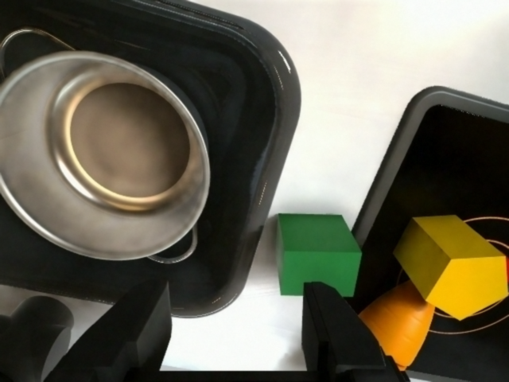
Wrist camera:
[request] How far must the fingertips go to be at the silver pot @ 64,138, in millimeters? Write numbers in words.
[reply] One hundred seventy-eight millimetres
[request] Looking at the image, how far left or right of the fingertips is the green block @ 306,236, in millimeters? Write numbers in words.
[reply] Right by thirty-three millimetres
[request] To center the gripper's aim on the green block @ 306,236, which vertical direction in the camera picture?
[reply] Up
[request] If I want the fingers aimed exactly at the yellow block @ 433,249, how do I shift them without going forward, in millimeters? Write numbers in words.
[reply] Right by ninety-six millimetres; up by seven millimetres
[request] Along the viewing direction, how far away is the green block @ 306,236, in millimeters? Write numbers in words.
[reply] One hundred sixty-four millimetres
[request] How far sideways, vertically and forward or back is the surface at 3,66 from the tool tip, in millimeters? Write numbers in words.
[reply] Left by one hundred twenty-four millimetres; up by ninety-five millimetres; forward by sixty-nine millimetres
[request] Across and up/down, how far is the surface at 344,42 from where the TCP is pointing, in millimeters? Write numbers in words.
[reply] Right by forty-nine millimetres; up by one hundred four millimetres
